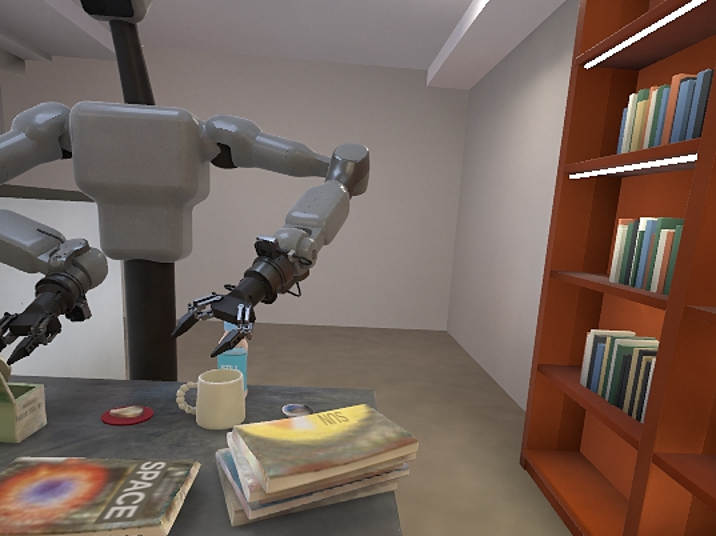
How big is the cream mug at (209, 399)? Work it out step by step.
Actual size ≈ 12.6 cm
Endpoints: (176, 399), (245, 399)
Size in pixels = 245 - 176 = 69 px
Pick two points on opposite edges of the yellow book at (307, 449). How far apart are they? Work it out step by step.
Actual size ≈ 20.9 cm
Endpoints: (246, 460), (409, 433)
Size in pixels = sqrt((409 - 246)^2 + (460 - 433)^2) = 165 px
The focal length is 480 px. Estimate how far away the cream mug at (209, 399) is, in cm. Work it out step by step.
Depth = focal length * actual size / size in pixels = 480 * 12.6 / 69 = 87.7 cm
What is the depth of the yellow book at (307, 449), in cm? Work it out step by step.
Depth = focal length * actual size / size in pixels = 480 * 20.9 / 165 = 60.8 cm
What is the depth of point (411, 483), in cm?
213.7
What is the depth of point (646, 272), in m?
1.608
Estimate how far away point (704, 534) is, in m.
1.448
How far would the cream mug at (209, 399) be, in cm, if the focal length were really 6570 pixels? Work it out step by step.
Depth = focal length * actual size / size in pixels = 6570 * 12.6 / 69 = 1199.7 cm
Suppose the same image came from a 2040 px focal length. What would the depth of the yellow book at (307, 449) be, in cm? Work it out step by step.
Depth = focal length * actual size / size in pixels = 2040 * 20.9 / 165 = 258.4 cm
